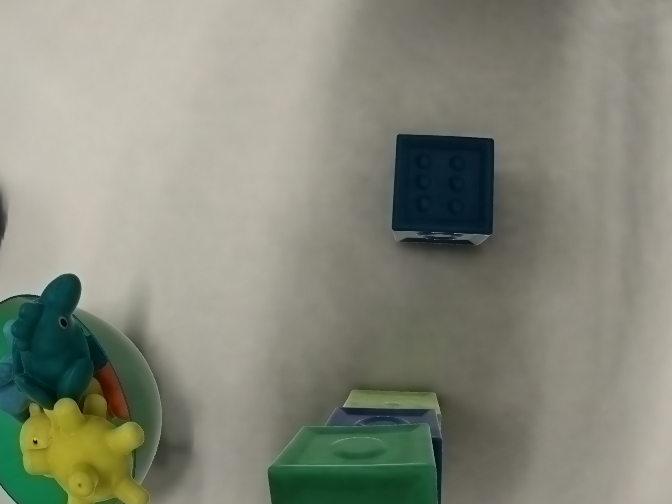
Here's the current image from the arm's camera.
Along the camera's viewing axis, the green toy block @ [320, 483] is 13.8 cm out.
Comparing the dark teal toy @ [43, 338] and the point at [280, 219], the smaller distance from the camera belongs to the dark teal toy @ [43, 338].
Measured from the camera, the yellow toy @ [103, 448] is 21.3 cm away.
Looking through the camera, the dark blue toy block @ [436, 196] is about 24.7 cm away.
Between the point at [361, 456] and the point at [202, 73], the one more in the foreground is the point at [361, 456].
